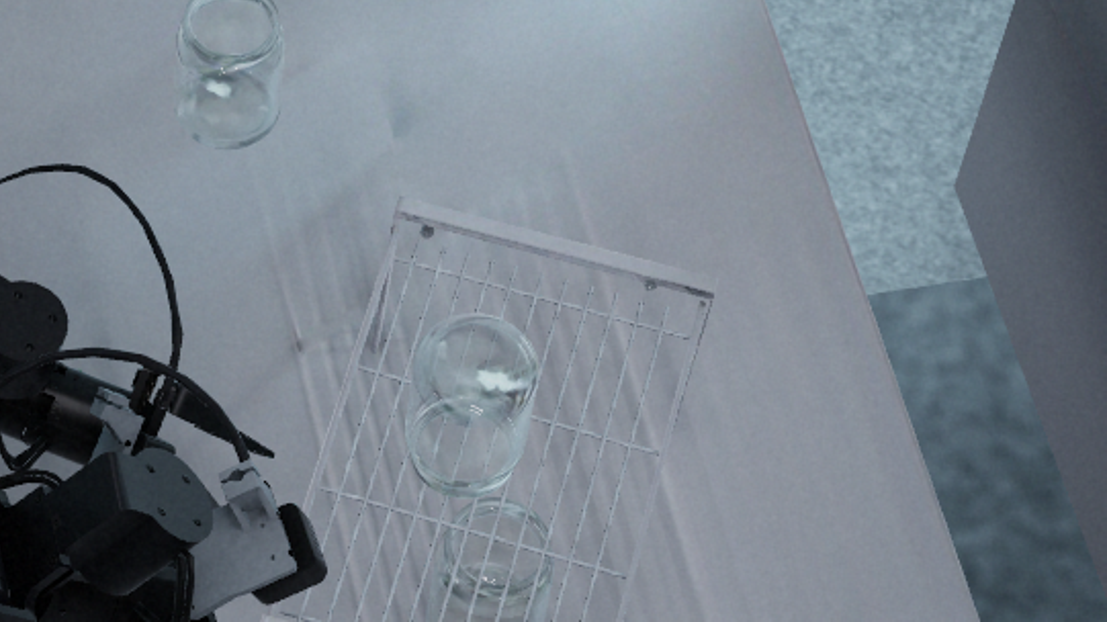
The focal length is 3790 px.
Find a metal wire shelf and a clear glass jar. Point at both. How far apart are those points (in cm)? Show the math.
Metal wire shelf: pixel (471, 228), depth ≈ 251.3 cm
Clear glass jar: pixel (230, 37), depth ≈ 276.7 cm
Gap in the image plane ≈ 20.9 cm
Depth gap = 276.7 − 251.3 = 25.4 cm
Straight-line distance = √(gap in the image plane² + depth gap²) = √(20.9² + 25.4²) = 32.9 cm
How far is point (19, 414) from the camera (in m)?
2.456
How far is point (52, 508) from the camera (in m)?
1.975
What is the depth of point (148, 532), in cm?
195.8
